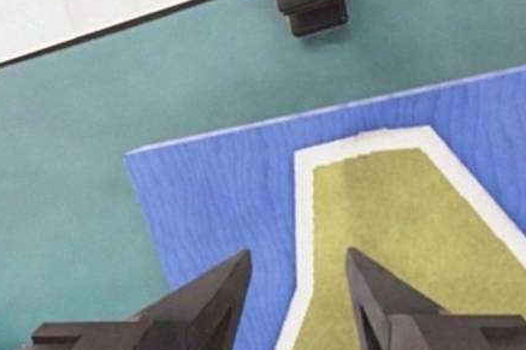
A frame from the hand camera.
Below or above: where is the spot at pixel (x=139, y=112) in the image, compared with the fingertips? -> above
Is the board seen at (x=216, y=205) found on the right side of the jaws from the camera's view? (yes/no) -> no
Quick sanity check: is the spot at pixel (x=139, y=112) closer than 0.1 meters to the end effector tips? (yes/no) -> no
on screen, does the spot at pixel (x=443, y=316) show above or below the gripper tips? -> below
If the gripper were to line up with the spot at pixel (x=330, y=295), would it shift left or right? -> right
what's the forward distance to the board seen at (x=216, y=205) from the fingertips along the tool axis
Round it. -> 4 centimeters
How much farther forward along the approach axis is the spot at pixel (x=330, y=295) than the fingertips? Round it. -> 3 centimeters
